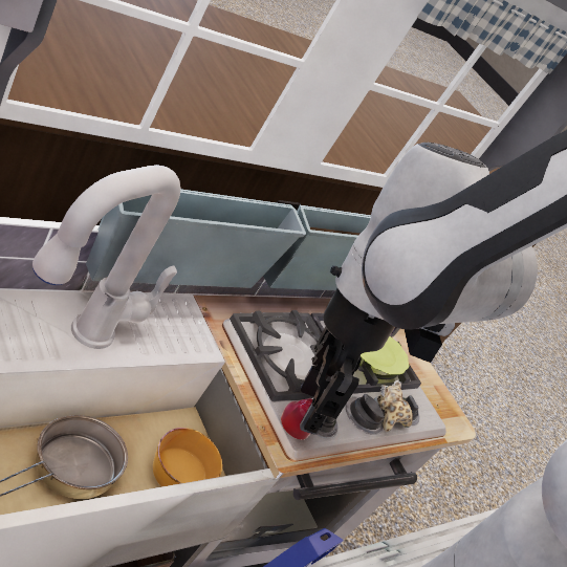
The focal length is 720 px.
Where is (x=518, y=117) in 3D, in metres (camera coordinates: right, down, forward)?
(0.315, -0.222, 0.971)

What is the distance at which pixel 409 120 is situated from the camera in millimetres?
1459

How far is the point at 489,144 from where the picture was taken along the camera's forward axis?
1001mm

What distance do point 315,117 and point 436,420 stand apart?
0.464 meters

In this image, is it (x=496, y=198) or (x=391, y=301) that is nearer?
(x=496, y=198)

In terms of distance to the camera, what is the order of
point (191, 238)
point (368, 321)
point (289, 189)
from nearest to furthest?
point (368, 321)
point (191, 238)
point (289, 189)

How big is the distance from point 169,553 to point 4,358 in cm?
37.8

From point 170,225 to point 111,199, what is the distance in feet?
0.542

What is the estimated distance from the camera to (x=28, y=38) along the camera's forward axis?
53.6 centimetres

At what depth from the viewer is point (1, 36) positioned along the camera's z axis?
1.837 ft

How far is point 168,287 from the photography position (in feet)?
3.045

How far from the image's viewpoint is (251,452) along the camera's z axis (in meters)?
0.851

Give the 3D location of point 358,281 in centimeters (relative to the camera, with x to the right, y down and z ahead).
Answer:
(7.6, -0.2, 72.8)

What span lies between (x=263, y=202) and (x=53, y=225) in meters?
0.249

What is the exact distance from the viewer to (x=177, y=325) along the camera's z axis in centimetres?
90.5

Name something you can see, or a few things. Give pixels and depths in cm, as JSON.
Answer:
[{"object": "spotted cheetah plush", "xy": [387, 399], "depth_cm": 94.6}, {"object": "tap spout", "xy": [106, 190], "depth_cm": 61.6}, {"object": "tap lever", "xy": [149, 303], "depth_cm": 82.2}, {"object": "silver metal pot", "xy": [84, 467], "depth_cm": 80.5}, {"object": "stove knob", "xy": [365, 413], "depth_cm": 92.7}]

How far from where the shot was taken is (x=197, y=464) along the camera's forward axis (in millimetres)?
879

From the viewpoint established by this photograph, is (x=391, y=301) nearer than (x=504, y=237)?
No
